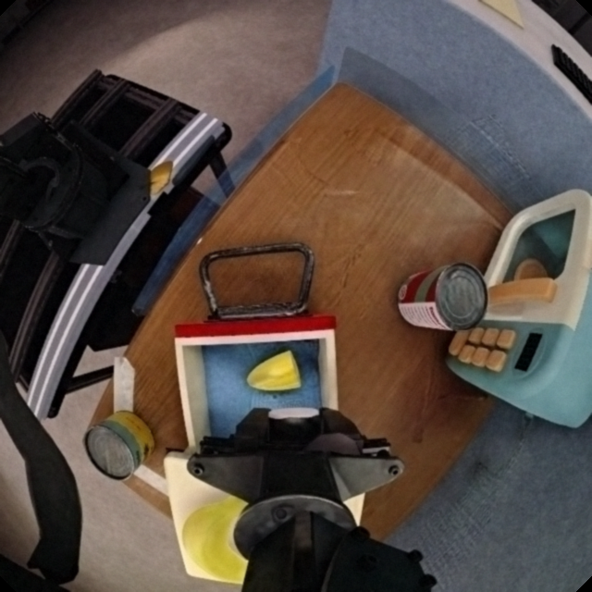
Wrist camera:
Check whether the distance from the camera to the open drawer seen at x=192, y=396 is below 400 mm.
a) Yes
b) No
a) Yes
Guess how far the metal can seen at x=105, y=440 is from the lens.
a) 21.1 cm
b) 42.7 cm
a) 21.1 cm
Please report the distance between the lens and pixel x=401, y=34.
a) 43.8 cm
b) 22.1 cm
b) 22.1 cm
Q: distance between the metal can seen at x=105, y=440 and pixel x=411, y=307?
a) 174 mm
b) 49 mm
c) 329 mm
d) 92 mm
c) 329 mm
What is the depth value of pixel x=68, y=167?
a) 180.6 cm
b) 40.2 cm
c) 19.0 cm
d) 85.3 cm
c) 19.0 cm
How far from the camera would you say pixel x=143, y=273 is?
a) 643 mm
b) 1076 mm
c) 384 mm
a) 643 mm
